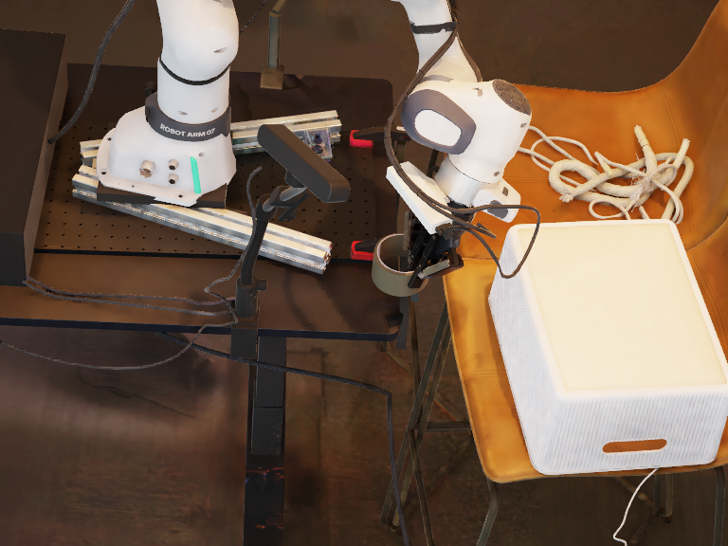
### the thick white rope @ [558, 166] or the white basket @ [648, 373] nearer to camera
white basket

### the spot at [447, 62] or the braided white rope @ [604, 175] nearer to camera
spot at [447, 62]

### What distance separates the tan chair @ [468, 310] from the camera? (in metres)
3.22

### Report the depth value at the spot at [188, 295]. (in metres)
3.13

